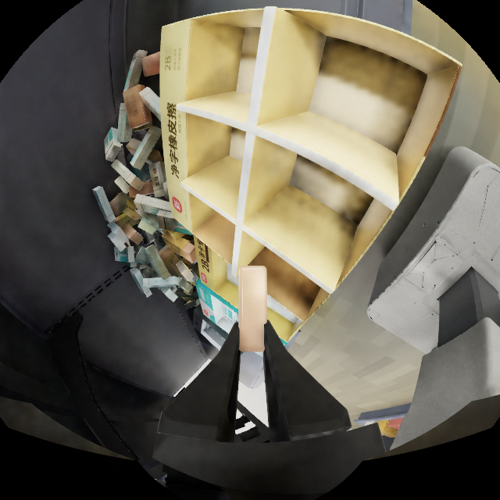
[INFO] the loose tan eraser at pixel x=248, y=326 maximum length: 0.05 m
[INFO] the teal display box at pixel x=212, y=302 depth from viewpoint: 0.32 m
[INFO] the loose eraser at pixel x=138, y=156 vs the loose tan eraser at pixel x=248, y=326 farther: the loose eraser
